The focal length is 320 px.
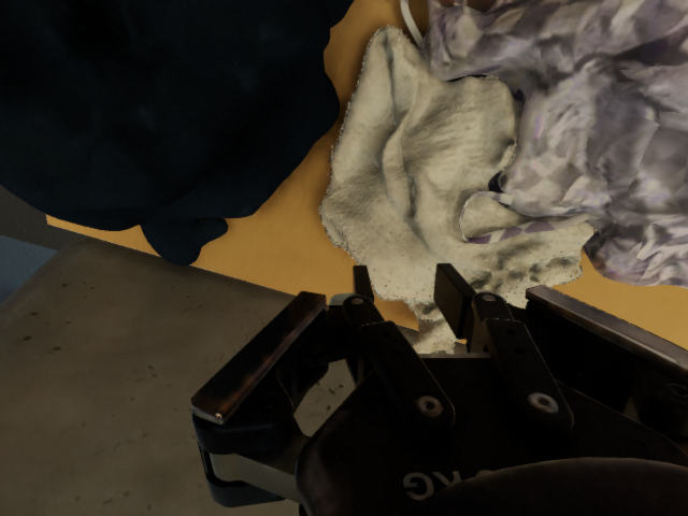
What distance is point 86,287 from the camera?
0.845 ft

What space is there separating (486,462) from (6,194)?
5.079 feet

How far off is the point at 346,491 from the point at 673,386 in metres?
0.09

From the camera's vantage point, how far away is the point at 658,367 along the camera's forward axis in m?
0.09

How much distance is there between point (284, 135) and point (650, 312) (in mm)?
429

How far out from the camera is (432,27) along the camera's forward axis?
174 millimetres

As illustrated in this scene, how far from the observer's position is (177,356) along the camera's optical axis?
0.25 metres

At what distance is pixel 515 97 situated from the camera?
0.19m

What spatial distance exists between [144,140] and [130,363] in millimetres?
170

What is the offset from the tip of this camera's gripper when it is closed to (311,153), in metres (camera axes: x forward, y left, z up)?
(0.067, 0.055, 0.090)

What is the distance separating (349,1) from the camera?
16.5 cm

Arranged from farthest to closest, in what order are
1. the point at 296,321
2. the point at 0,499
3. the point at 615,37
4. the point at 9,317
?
the point at 9,317 > the point at 0,499 > the point at 615,37 > the point at 296,321

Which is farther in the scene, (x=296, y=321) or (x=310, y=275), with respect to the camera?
(x=310, y=275)

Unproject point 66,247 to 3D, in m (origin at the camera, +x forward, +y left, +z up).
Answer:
(0.292, 0.252, 0.009)

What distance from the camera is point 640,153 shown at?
156 mm

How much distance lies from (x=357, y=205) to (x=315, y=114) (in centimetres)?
6.7

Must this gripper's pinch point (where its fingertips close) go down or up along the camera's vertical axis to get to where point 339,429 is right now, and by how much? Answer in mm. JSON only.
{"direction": "down", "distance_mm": 27}

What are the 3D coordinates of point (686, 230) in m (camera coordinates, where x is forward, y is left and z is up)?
(0.173, -0.184, 0.015)

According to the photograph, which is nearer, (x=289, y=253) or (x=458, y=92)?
(x=458, y=92)

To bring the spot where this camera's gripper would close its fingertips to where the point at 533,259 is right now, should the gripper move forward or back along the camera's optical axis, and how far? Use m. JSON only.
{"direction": "forward", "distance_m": 0.044}

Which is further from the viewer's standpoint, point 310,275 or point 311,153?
point 310,275

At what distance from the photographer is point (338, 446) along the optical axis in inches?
2.76

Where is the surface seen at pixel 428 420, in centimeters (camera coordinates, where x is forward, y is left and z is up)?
(6.8, -1.8, -3.4)

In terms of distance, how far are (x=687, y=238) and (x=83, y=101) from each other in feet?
1.02

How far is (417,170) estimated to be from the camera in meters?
0.20

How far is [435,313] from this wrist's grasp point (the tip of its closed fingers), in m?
0.10

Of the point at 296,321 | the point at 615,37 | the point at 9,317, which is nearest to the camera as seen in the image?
the point at 296,321
